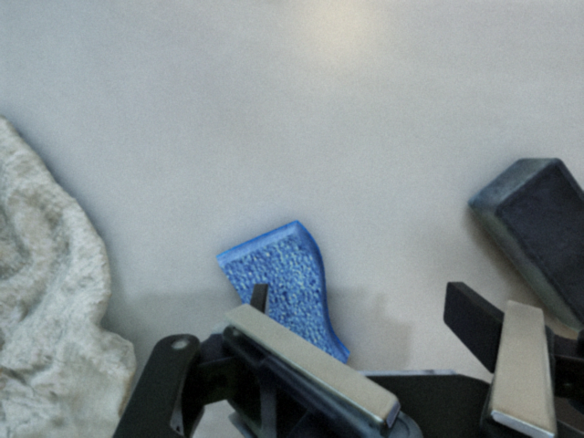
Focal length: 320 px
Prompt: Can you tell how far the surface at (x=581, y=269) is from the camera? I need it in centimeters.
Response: 20.6 centimeters.

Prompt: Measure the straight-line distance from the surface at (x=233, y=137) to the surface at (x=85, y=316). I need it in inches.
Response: 5.6 inches.

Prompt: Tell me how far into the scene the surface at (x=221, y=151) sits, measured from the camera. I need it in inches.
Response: 8.6 inches.

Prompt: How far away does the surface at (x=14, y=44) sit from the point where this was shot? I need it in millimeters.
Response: 204 millimeters.

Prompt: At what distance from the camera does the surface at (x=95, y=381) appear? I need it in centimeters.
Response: 20.5 centimeters.

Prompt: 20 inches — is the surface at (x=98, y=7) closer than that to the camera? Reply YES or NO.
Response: YES.

